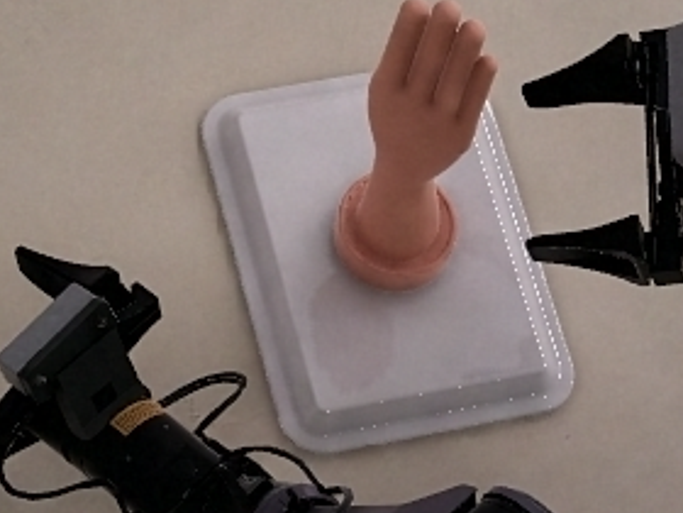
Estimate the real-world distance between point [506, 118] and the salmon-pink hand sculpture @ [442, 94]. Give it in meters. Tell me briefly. About 0.26 m.
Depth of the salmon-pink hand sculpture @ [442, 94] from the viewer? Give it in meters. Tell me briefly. 1.72 m or so.
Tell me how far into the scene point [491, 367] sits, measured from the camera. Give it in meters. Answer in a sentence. Its depth is about 1.87 m.
